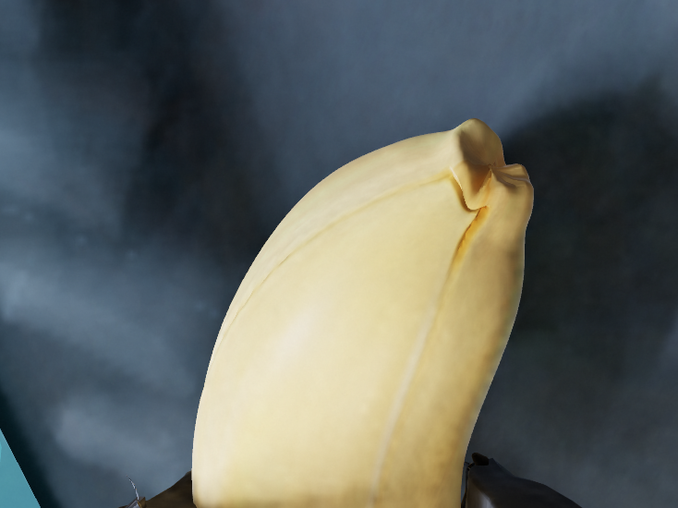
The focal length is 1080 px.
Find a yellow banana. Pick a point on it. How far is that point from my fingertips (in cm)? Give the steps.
Where the fingertips would meet: at (339, 475), depth: about 14.6 cm
Yellow banana: at (279, 485), depth: about 11.9 cm
Forward = object depth - fingertip depth = 11.9 - 14.6 = -2.7 cm
Right of the fingertips: about -0.7 cm
Down from the fingertips: about -0.5 cm
Straight-line distance = sqrt(forward^2 + right^2 + down^2) = sqrt((-2.7)^2 + (-0.7)^2 + (-0.5)^2) = 2.8 cm
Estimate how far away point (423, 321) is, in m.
0.11
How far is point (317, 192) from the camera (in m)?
0.12
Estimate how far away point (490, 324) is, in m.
0.11
